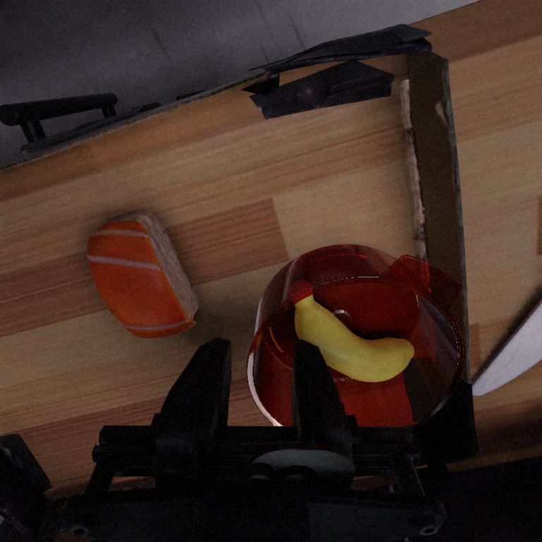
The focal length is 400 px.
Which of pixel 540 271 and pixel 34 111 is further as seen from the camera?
pixel 34 111

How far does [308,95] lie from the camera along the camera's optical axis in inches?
5.81

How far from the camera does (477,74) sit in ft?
0.477

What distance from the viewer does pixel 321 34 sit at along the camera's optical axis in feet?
1.955

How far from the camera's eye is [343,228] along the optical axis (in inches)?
6.75

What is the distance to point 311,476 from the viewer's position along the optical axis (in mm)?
120

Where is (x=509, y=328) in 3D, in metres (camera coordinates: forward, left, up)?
(0.196, -0.118, -0.028)

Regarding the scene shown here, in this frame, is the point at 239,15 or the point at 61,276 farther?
the point at 239,15

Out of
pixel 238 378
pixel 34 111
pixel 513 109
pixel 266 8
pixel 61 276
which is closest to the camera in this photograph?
pixel 513 109

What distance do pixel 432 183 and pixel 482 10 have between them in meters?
0.059

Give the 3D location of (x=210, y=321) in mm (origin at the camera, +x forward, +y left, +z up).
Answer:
(192, 29, -25)

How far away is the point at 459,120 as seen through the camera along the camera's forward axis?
15.2cm

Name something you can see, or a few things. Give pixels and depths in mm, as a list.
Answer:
- yellow toy banana (392, 361): 180 mm

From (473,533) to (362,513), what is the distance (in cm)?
15.7

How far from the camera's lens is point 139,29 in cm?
59.2

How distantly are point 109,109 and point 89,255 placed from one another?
0.342 metres

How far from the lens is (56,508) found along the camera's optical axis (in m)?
0.243

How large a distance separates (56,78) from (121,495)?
694 millimetres
